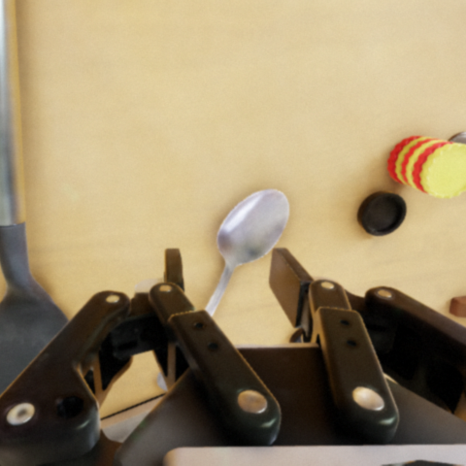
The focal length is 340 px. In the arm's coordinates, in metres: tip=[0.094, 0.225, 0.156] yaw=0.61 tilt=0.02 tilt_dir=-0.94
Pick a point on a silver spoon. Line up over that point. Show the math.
Silver spoon: at (254, 217)
Where the gripper would land: (207, 217)
Offset right in the image: about 0.032 m
Offset up in the image: about 0.002 m
Image right, in the arm's axes = (cos(yaw), sin(yaw)) = (cos(0.61), sin(0.61)) = (0.820, 0.573)
Image up, in the arm's axes = (-sin(yaw), cos(yaw)) = (-0.573, 0.820)
Move = offset right * image right + offset up * image up = 0.032 * (0.820, 0.573) + 0.002 * (-0.573, 0.820) = (0.025, 0.020) m
New position = tip + move = (0.094, 0.225) + (0.025, 0.020) = (0.119, 0.245) m
Length of the move = sqrt(0.025^2 + 0.020^2) = 0.032 m
Lined up to begin with (within 0.02 m)? 0.032 >= 0.02, so no
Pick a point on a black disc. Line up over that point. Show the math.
Black disc: at (371, 212)
Where the gripper would land: (207, 217)
Offset right in the image: about 0.116 m
Offset up in the image: about 0.005 m
Image right, in the arm's axes = (cos(yaw), sin(yaw)) = (cos(0.61), sin(0.61)) = (0.820, 0.573)
Image up, in the arm's axes = (-sin(yaw), cos(yaw)) = (-0.573, 0.820)
Move = offset right * image right + offset up * image up = 0.116 * (0.820, 0.573) + 0.005 * (-0.573, 0.820) = (0.092, 0.071) m
New position = tip + move = (0.094, 0.225) + (0.092, 0.071) = (0.186, 0.296) m
Length of the move = sqrt(0.092^2 + 0.071^2) = 0.116 m
Lined up to begin with (within 0.02 m)? 0.116 >= 0.02, so no
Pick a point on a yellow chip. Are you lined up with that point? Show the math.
Yellow chip: at (440, 181)
Where the gripper would land: (207, 217)
Offset right in the image: about 0.134 m
Offset up in the image: about 0.035 m
Image right, in the arm's axes = (cos(yaw), sin(yaw)) = (cos(0.61), sin(0.61)) = (0.820, 0.573)
Image up, in the arm's axes = (-sin(yaw), cos(yaw)) = (-0.573, 0.820)
Move = offset right * image right + offset up * image up = 0.134 * (0.820, 0.573) + 0.035 * (-0.573, 0.820) = (0.090, 0.105) m
New position = tip + move = (0.094, 0.225) + (0.090, 0.105) = (0.184, 0.330) m
Length of the move = sqrt(0.090^2 + 0.105^2) = 0.138 m
Lined up (within 0.02 m)? 0.138 >= 0.02, so no
